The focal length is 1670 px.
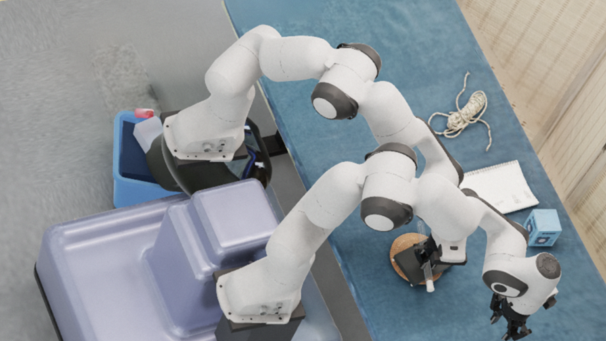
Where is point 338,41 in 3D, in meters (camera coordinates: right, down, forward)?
(0.102, -0.376, 4.871)

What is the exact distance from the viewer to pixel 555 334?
4514 millimetres

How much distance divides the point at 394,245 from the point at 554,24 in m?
1.07

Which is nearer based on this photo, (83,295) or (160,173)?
(83,295)

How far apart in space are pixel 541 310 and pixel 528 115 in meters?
1.13

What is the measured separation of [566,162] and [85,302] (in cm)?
155.7

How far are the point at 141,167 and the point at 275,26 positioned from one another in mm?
635

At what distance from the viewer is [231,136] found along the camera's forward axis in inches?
176.21

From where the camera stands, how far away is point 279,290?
13.867 feet

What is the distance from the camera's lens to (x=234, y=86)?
13.846 feet

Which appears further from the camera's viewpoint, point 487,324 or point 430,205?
point 487,324

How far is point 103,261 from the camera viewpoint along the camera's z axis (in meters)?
4.70

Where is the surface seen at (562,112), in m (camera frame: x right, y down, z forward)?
(0.838, -0.186, 5.406)

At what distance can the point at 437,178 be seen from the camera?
12.446 feet

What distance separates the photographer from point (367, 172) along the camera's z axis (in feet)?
12.56

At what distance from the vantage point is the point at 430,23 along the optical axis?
4996mm

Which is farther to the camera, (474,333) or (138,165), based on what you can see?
(138,165)
